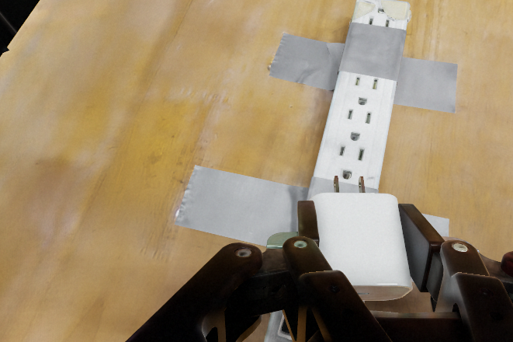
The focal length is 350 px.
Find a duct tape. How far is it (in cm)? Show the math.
Location: (296, 62)
Edge pixels: (280, 41), (456, 78)
Span in the image = sqrt((456 - 280)**2 + (78 - 41)**2) = 180 px
Physical span ~ 14.9 cm
Depth = focal length * physical span / span in the image = 350 * 14.9 / 180 = 29.0 cm
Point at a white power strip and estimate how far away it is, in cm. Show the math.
Location: (357, 105)
Edge pixels: (326, 123), (387, 135)
Span in the image = sqrt((387 - 326)**2 + (135 - 123)**2) = 62 px
Physical span ~ 4.2 cm
Depth = focal length * physical span / span in the image = 350 * 4.2 / 62 = 23.7 cm
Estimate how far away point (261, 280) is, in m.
0.108
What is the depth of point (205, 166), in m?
0.264
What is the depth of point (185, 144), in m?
0.272
